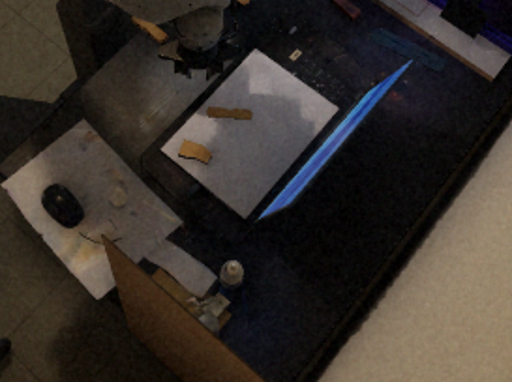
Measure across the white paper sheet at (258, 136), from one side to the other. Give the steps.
True size: about 21.1 cm
Edges: (210, 95), (291, 164)
Size in the image = sqrt((291 - 210)^2 + (164 - 95)^2) = 106 px
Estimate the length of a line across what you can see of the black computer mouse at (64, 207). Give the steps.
True size: about 9.0 cm
Edges: (46, 189), (79, 222)
Size in the image = sqrt((79 - 46)^2 + (222 - 189)^2) = 47 px
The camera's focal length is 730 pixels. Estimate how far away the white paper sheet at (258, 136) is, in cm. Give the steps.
Depth = focal length * true size / size in the image = 730 * 21.1 / 106 = 145.3 cm
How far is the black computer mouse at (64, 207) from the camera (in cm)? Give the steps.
Depth = focal length * true size / size in the image = 730 * 9.0 / 47 = 139.8 cm
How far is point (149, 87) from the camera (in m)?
1.503
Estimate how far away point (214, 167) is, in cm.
138.6
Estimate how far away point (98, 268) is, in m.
1.333
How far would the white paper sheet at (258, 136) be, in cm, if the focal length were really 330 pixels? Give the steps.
Depth = focal length * true size / size in the image = 330 * 21.1 / 106 = 65.7 cm
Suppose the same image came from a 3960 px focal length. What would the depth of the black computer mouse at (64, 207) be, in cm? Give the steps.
Depth = focal length * true size / size in the image = 3960 * 9.0 / 47 = 758.3 cm
